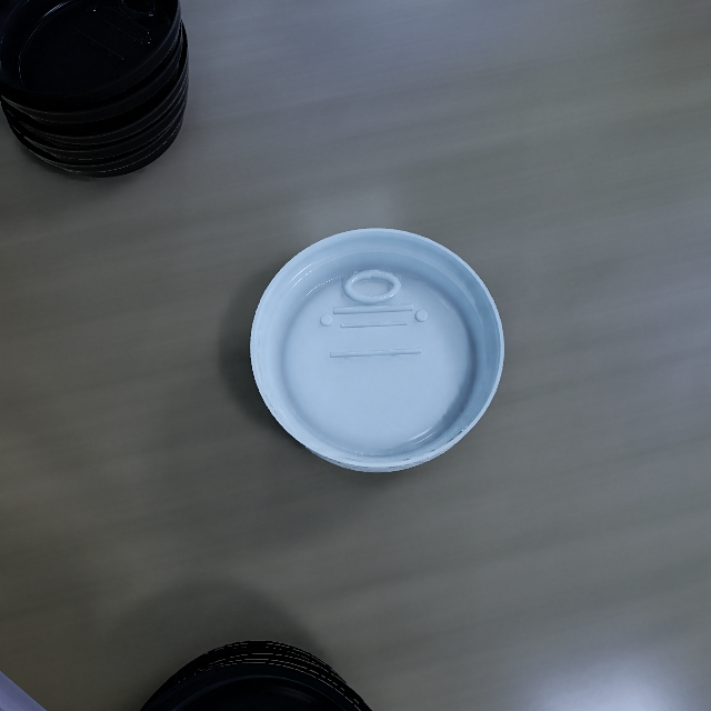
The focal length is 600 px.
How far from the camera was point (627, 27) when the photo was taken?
309 mm

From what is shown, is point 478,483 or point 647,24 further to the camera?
point 647,24

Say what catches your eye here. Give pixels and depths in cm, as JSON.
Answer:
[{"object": "white lid", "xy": [389, 376], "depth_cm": 21.0}]

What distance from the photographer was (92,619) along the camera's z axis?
221 mm

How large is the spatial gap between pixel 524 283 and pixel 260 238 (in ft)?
0.390

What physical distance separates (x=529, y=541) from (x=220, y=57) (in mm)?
270

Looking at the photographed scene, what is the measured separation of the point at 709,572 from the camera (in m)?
0.225

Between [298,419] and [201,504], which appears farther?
[201,504]

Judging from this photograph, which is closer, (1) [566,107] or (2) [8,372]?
(2) [8,372]

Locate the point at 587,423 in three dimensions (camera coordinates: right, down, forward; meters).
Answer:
(0.093, 0.028, 0.243)

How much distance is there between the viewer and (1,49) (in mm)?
250

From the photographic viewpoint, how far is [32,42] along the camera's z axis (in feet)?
0.856

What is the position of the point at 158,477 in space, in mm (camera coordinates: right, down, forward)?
(-78, 48, 238)

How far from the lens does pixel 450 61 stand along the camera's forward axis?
30.2 centimetres

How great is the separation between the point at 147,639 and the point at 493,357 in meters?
0.160

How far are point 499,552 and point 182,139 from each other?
0.233 m

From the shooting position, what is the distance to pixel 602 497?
0.234 m

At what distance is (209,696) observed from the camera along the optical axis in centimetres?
17.2
